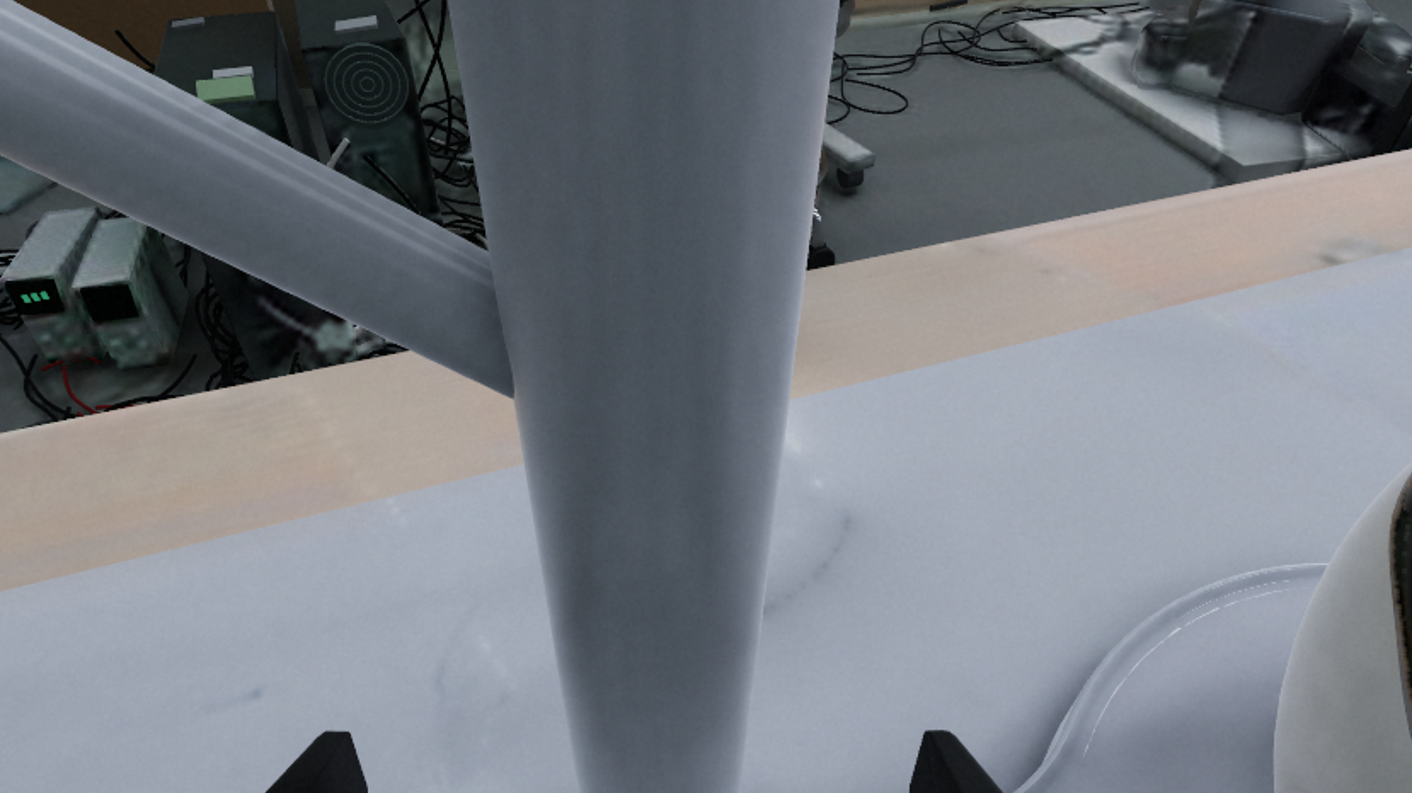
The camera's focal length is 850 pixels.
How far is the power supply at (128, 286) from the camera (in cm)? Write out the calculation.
Real size: about 26.8 cm
Opposite edges: (97, 223), (167, 364)
Apparent size = sqrt((167 - 97)^2 + (364 - 223)^2) = 157 px
Depth = focal length * real size / apparent size = 850 * 26.8 / 157 = 145.1 cm
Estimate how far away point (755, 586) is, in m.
0.067
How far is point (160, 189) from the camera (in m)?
0.048
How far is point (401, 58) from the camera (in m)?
1.261
